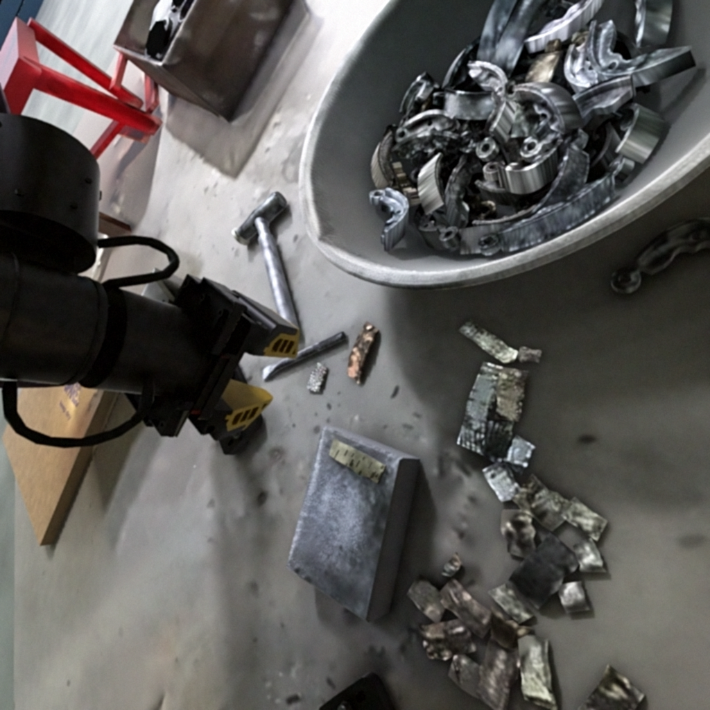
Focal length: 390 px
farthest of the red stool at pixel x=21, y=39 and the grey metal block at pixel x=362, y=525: The red stool
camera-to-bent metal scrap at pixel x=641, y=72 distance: 26.8 cm
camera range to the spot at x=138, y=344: 20.3 cm
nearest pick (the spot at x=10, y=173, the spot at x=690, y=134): The spot at x=10, y=173
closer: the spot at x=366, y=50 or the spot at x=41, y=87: The spot at x=366, y=50
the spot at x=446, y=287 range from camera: 25.1 cm
